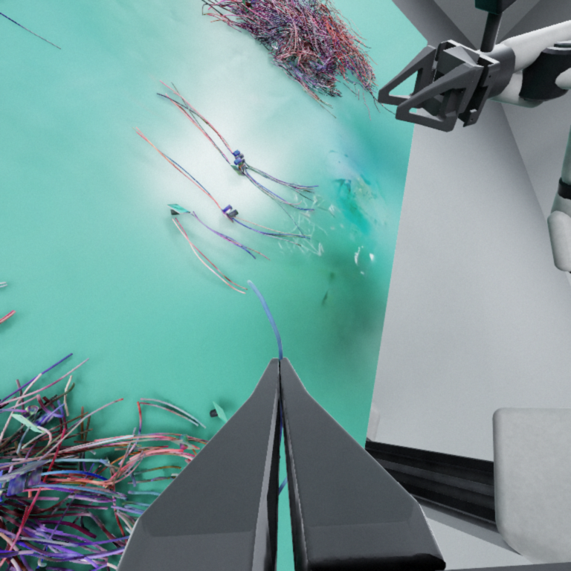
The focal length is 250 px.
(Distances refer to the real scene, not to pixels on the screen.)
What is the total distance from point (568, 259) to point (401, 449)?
0.501 m

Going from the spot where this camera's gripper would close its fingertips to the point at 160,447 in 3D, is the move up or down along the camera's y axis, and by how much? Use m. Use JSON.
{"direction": "down", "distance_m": 0.099}

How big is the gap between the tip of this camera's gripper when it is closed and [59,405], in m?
0.194

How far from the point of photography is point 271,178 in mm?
408

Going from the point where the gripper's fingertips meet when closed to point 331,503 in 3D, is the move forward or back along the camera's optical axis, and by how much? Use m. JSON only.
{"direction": "back", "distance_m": 0.074}

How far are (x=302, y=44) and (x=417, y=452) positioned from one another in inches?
38.18

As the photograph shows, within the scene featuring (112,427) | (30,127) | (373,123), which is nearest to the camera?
(112,427)

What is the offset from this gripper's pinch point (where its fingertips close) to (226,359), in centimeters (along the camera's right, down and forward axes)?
(-6.1, 4.2, 15.5)

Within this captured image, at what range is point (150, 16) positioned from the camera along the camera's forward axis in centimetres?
42.3

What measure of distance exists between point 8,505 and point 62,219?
0.750 feet

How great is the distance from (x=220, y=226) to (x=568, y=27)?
1.490ft

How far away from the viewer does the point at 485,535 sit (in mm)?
429

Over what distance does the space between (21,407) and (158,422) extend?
9.6 centimetres

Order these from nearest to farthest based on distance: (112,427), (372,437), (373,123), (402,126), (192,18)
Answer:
(112,427) → (192,18) → (373,123) → (402,126) → (372,437)

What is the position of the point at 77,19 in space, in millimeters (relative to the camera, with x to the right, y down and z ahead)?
(-289, -370, 348)

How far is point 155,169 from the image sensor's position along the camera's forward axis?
316mm

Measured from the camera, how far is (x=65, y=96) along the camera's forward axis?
29.6 centimetres

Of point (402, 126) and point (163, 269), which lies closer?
point (163, 269)

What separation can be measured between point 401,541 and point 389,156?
30.70 inches

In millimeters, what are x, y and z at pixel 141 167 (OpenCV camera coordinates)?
(-177, -145, 308)

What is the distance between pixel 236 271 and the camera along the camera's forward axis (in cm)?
31.5

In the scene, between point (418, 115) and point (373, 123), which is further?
point (373, 123)

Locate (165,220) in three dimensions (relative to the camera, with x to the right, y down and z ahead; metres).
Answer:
(-0.142, -0.077, 0.296)

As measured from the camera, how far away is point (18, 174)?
9.56 inches

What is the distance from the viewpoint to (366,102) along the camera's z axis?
0.730m

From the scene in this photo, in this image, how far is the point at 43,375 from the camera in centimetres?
19.8

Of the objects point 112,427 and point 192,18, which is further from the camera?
point 192,18
